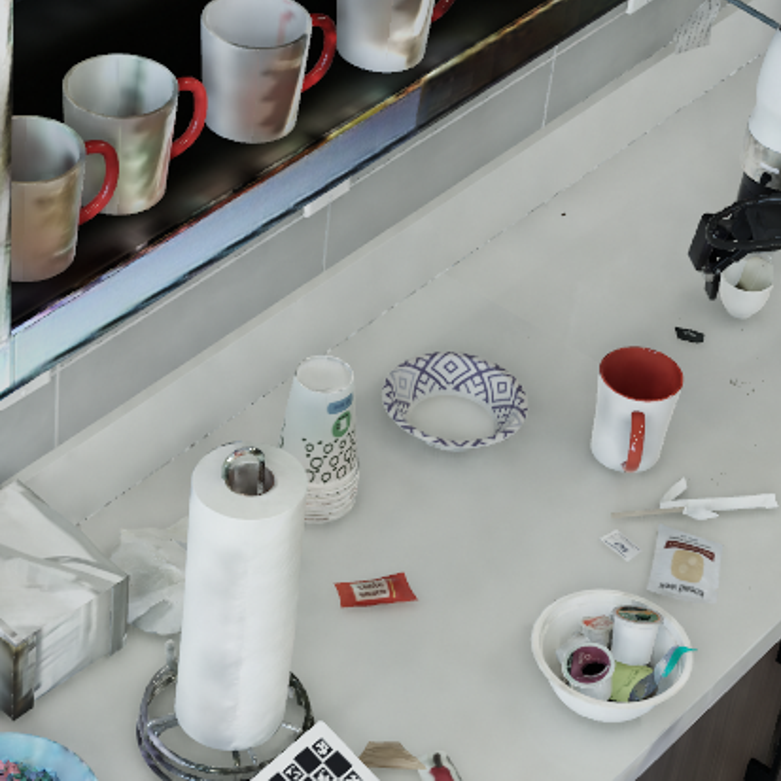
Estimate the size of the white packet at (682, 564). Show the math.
Actual span ≈ 6.9 cm
Opposite edges: (654, 559), (720, 571)
Span in pixels = √((720 - 654)² + (571 - 559)²) = 67 px
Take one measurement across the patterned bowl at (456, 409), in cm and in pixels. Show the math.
Actual span ≈ 15.6 cm
Opposite edges: (381, 401), (527, 401)
Span in pixels = 527 - 381 = 146 px
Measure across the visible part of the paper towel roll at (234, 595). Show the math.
Actual span ≈ 9.8 cm
Opposite edges: (185, 592), (298, 600)
Span in pixels = √((298 - 185)² + (600 - 592)²) = 113 px
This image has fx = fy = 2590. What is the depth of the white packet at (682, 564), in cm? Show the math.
Depth = focal length · actual span / span in pixels = 2590 · 6.9 / 67 = 266.7 cm
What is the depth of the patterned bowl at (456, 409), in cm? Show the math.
Depth = focal length · actual span / span in pixels = 2590 · 15.6 / 146 = 276.7 cm
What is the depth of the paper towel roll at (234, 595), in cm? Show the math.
Depth = focal length · actual span / span in pixels = 2590 · 9.8 / 113 = 224.6 cm
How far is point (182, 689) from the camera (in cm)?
231.3
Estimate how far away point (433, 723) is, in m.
2.434
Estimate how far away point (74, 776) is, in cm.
226.6
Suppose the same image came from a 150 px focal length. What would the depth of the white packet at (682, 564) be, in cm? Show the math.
Depth = focal length · actual span / span in pixels = 150 · 6.9 / 67 = 15.4 cm
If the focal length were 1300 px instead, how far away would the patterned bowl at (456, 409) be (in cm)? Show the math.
Depth = focal length · actual span / span in pixels = 1300 · 15.6 / 146 = 138.9 cm
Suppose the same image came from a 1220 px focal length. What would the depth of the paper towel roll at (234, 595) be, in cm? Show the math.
Depth = focal length · actual span / span in pixels = 1220 · 9.8 / 113 = 105.8 cm
